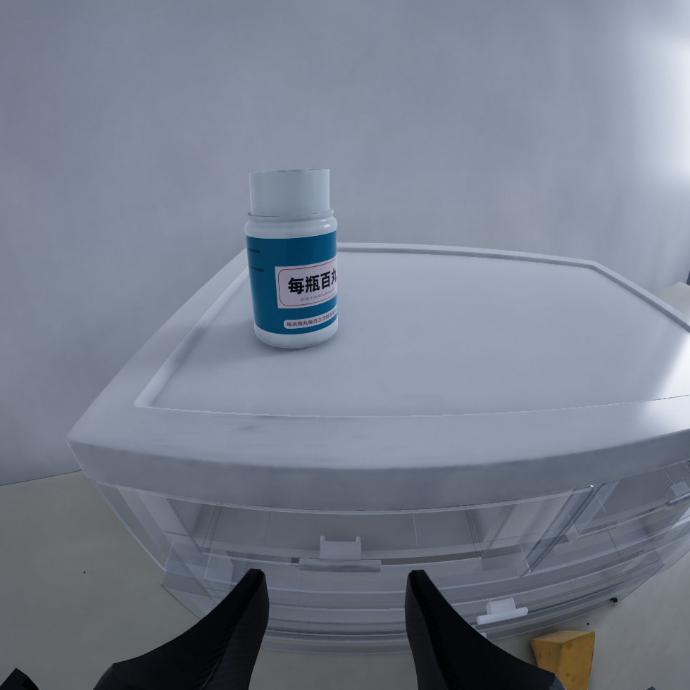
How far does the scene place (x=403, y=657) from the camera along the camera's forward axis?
19.1 centimetres

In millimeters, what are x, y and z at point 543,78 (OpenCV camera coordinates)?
(308, -416, 376)

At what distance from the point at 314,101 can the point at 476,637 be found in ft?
1.27

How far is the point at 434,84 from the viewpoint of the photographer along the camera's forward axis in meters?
0.32

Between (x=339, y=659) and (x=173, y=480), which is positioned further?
(x=339, y=659)

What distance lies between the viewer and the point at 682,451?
86 mm

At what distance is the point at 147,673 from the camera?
0.04m

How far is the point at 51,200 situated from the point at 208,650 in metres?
0.34

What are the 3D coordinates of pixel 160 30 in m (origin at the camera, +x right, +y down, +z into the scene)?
(-0.163, -0.276, 0.191)

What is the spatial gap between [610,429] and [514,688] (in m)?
0.08

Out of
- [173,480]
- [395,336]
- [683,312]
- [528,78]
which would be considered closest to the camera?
[173,480]

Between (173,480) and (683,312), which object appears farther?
(683,312)

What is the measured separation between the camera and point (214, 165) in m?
0.28

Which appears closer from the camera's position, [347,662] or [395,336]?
[395,336]

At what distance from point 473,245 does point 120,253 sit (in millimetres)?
433

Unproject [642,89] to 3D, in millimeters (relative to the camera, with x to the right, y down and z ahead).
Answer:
(763, -659, 495)

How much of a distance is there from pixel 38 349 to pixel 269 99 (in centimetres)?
33.6

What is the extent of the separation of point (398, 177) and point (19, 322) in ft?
1.43

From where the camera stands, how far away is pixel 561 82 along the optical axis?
1.285 feet

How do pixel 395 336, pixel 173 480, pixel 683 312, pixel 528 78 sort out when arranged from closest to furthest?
pixel 173 480, pixel 395 336, pixel 528 78, pixel 683 312

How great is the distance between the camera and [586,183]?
0.52 metres

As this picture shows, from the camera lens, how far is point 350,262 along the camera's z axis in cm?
25.1

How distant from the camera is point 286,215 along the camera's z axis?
116 mm
